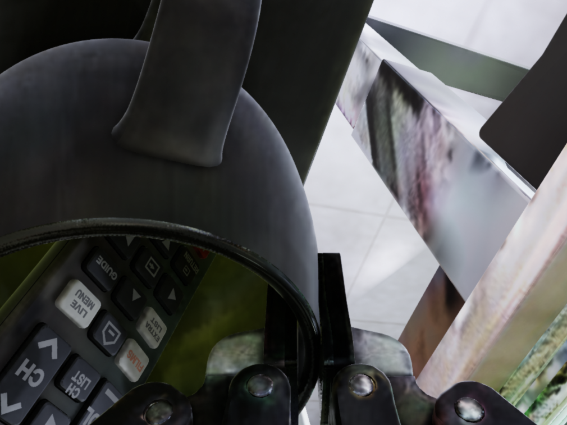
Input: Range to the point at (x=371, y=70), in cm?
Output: 58.9 cm.
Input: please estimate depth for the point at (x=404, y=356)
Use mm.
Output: 115 mm.
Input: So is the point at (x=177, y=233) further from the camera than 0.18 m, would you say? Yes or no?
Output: No.
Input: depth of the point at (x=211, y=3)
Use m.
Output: 0.099 m.
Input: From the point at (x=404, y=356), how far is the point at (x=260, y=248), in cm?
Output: 3.9 cm.
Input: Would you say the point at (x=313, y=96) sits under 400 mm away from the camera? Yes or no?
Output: Yes.
